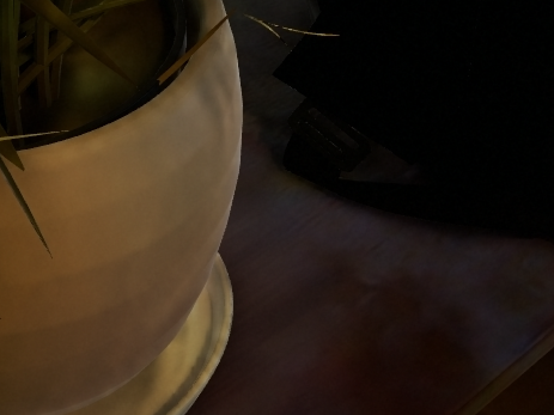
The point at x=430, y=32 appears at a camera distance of 482 millimetres.
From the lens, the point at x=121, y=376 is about 390 millimetres away.
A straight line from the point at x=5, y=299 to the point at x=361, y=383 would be 184 millimetres long.
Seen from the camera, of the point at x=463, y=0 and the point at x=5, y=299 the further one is the point at x=463, y=0.
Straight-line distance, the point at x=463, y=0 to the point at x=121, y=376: 221 millimetres.
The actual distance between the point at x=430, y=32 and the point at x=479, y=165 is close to 71 millimetres.
